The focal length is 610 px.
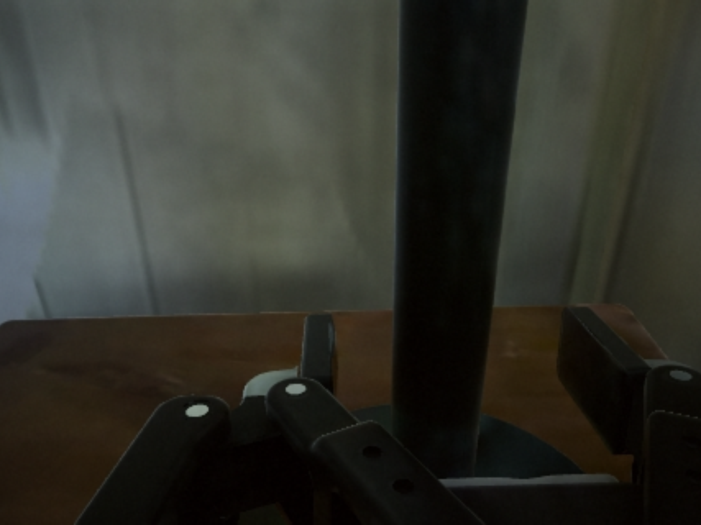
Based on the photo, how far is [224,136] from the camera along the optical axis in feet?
1.45

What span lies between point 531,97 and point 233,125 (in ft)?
0.74

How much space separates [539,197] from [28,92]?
0.39 metres

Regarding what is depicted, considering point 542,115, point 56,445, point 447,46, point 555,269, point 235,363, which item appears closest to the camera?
point 447,46

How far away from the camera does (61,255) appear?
0.47m

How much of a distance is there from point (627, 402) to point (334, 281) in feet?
1.29

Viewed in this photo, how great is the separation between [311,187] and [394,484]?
0.40 meters

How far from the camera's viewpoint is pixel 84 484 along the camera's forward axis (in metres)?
0.28

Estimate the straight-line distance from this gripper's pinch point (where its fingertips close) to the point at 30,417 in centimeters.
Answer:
25.2

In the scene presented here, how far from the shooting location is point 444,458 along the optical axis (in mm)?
170

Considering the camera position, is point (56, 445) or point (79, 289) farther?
point (79, 289)

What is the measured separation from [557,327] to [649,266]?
0.15 m

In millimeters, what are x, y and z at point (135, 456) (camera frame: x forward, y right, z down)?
(100, -35, 32)

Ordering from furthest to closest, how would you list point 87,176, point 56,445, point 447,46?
point 87,176, point 56,445, point 447,46

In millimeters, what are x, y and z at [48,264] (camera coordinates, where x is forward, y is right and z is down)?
(467, -231, 2)

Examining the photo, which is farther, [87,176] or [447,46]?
[87,176]

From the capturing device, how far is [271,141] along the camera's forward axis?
0.45 m

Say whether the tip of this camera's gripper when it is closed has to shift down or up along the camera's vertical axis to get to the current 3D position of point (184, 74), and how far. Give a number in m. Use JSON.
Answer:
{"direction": "up", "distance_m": 0.149}

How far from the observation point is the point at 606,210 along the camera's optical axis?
528 mm

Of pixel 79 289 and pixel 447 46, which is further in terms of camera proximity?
pixel 79 289

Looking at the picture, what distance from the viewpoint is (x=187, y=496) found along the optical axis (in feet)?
0.37

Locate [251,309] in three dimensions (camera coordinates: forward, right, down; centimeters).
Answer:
(51.7, -8.3, 4.0)

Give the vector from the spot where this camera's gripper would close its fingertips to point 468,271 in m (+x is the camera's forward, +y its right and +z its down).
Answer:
(-0.031, 0.002, -0.018)

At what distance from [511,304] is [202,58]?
1.107 feet

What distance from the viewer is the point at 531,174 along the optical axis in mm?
499

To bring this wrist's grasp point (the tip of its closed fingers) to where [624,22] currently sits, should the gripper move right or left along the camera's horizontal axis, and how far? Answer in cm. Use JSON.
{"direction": "right", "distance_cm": 17.6}

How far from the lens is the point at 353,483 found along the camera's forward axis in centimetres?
8.7
